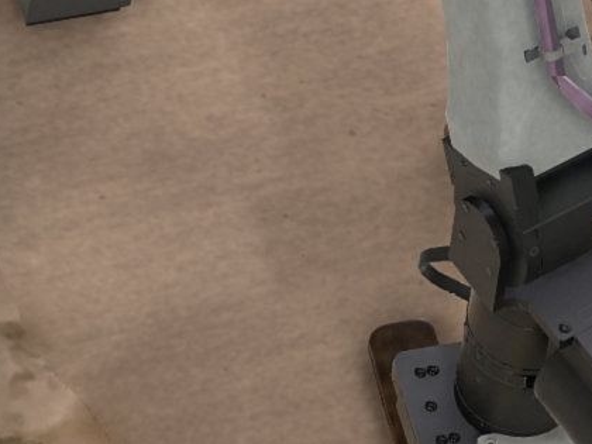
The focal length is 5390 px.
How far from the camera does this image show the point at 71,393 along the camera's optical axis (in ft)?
8.797

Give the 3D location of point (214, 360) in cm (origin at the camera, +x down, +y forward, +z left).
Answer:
(6.9, 270.3, 4.1)

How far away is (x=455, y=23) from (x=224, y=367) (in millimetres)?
441

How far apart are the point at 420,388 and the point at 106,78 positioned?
0.353 m

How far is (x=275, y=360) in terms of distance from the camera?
2.708 meters

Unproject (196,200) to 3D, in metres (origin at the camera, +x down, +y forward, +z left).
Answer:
(-0.011, 2.741, 0.050)

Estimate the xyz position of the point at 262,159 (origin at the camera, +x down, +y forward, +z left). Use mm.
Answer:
(-32, 2757, 17)

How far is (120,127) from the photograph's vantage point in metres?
2.753

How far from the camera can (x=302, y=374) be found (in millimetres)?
2707

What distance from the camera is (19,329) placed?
2.693 metres

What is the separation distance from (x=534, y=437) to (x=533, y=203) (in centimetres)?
18.4

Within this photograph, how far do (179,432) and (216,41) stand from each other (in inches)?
8.75

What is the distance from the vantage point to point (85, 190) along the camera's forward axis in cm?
273.4

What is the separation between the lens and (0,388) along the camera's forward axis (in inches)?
105.41

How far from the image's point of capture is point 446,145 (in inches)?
92.56

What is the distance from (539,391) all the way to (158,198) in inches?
15.70

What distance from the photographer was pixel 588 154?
2341 millimetres
